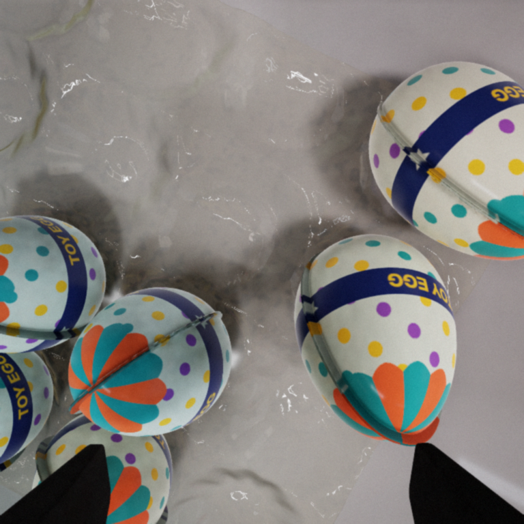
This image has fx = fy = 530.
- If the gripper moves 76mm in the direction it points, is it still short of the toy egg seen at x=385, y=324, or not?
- nope
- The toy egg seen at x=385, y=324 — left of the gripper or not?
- nope
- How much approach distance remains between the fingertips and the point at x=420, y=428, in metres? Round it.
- Approximately 0.03m.
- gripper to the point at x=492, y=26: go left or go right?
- Easy: right.
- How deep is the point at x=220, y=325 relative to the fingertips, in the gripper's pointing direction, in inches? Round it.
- Close to 3in.
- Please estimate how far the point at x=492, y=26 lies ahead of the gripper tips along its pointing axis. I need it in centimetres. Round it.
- 12cm in the pointing direction.
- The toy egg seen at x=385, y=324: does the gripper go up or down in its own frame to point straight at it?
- You'd move up.
